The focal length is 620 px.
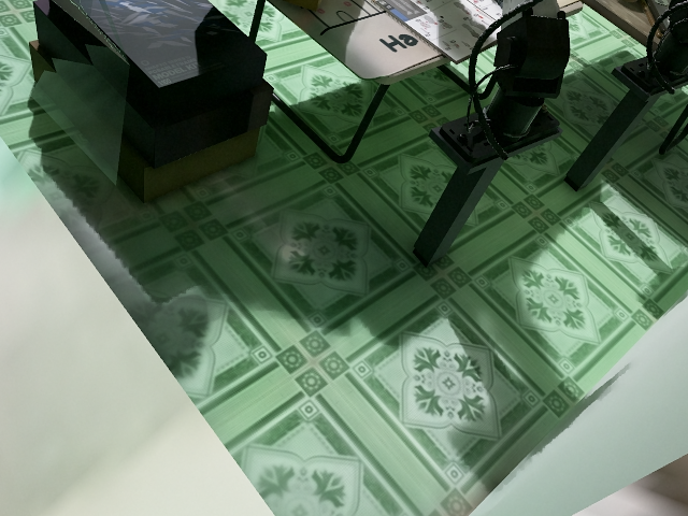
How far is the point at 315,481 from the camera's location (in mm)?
808

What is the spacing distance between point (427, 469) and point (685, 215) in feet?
3.010

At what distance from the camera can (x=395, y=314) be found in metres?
1.005

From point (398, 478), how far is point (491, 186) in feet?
2.161

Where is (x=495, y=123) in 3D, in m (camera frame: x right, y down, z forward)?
(0.206, -0.184, 0.842)

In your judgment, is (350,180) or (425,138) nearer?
(350,180)

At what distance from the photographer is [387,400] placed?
0.907 meters

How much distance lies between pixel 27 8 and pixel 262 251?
72.3 centimetres

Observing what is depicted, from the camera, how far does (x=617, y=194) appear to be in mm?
1363

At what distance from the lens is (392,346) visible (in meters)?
0.966

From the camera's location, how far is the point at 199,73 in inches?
35.60

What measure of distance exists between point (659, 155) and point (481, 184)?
813 millimetres

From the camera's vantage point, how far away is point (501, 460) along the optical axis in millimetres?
895

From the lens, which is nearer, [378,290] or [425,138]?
[378,290]

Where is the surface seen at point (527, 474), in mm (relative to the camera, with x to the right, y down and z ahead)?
(210, 248, 707)

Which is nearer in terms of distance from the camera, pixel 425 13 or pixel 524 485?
pixel 524 485

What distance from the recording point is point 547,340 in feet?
3.462
